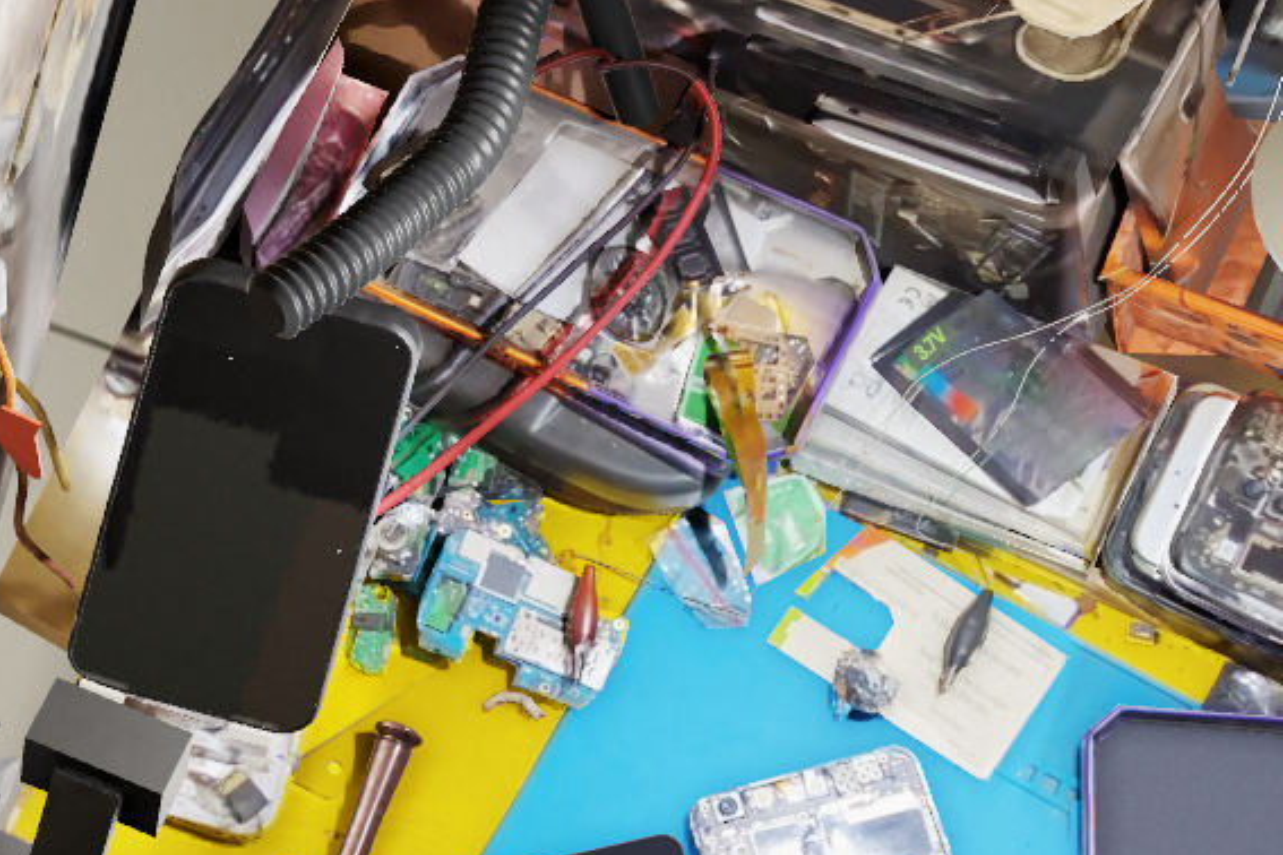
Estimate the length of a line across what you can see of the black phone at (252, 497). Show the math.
Real size ≈ 8.1 cm
Edge pixels: (118, 460), (370, 530)
Apparent size = √((370 − 118)² + (530 − 460)²) = 262 px
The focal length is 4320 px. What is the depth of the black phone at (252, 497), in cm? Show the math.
Depth = focal length × real size / apparent size = 4320 × 8.1 / 262 = 133.6 cm
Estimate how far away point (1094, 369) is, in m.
1.436
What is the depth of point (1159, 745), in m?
1.415
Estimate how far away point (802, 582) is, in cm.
145.3
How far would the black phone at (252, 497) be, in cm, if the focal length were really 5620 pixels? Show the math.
Depth = focal length × real size / apparent size = 5620 × 8.1 / 262 = 173.7 cm
